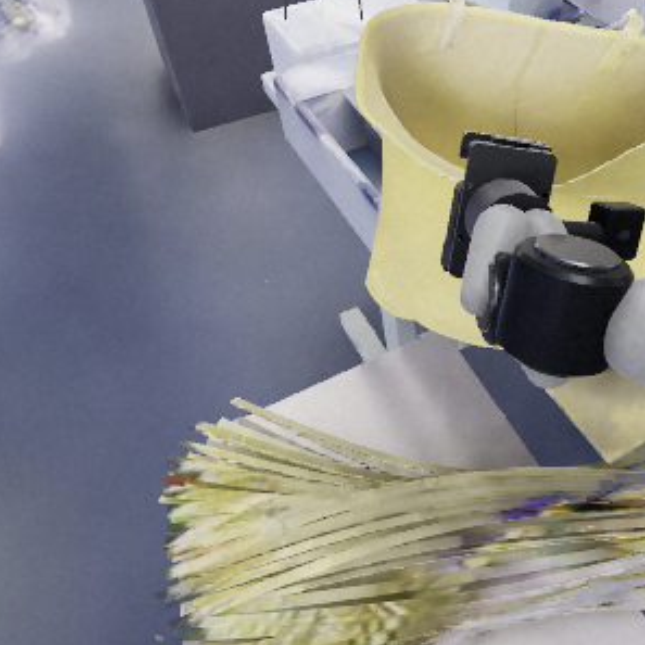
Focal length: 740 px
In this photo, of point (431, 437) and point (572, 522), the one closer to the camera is point (572, 522).
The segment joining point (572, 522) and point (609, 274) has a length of 63.5 centimeters.
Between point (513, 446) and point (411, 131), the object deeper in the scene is point (513, 446).
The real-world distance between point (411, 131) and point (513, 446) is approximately 49.9 centimeters.
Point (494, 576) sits 87.0 centimeters from the camera.
